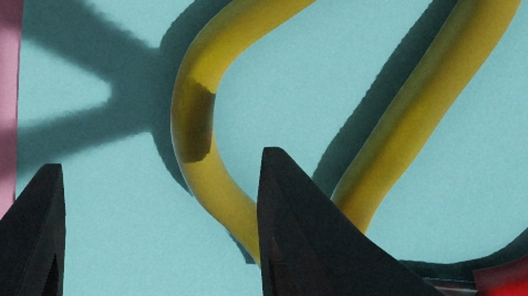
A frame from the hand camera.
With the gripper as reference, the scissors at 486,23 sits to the right.
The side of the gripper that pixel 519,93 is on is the right.
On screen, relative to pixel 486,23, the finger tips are lower.
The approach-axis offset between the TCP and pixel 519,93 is 2 cm.
